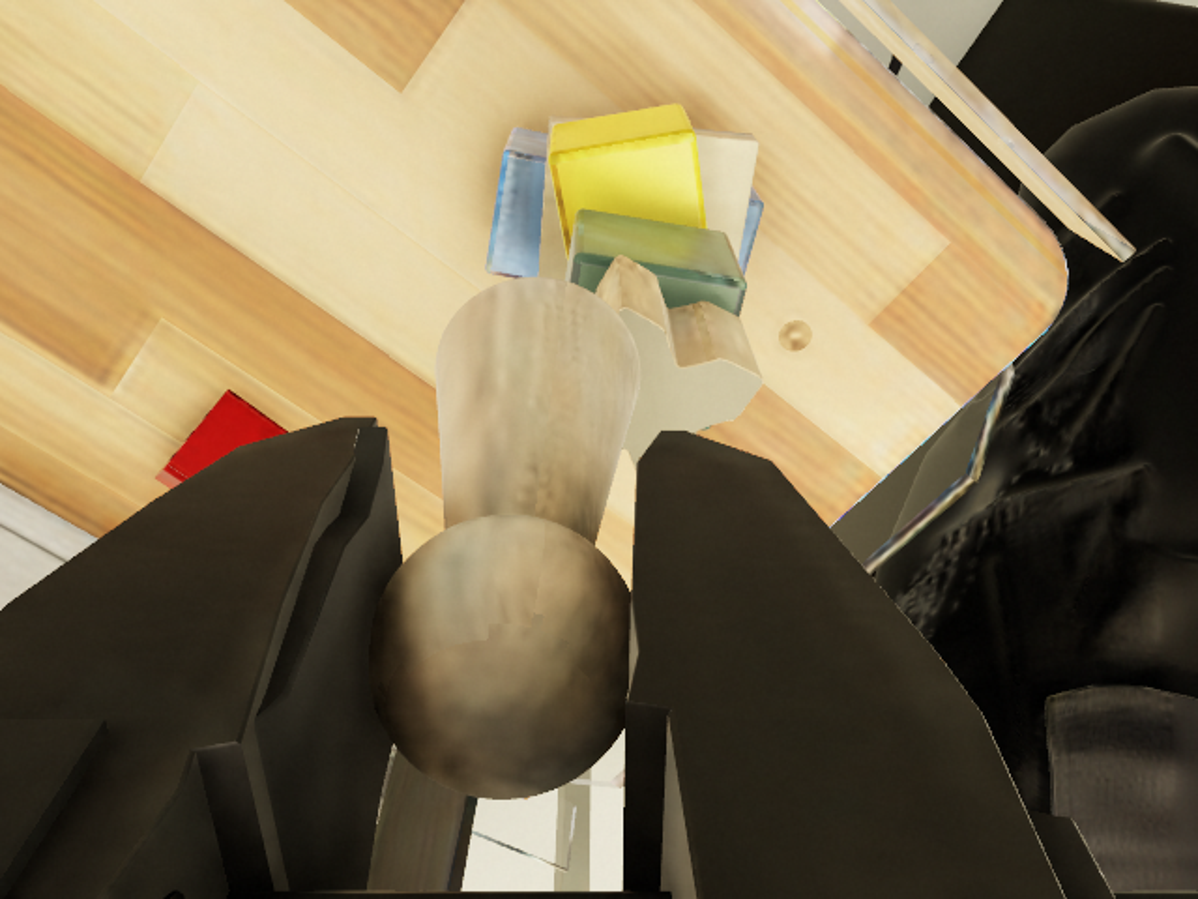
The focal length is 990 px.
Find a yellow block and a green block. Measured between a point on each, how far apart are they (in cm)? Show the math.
Yellow block: pixel (624, 171), depth ≈ 18.5 cm
Green block: pixel (601, 238), depth ≈ 17.2 cm
Offset across the image ≈ 1.6 cm
Depth offset = 18.5 - 17.2 = 1.3 cm
Total distance = √(offset across the image² + depth offset²) = √(1.6² + 1.3²) = 2.1 cm
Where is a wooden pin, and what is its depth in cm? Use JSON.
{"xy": [540, 697], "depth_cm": 6.2}
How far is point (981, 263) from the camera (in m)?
0.26
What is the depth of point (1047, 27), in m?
0.64
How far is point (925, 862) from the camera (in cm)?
4.0
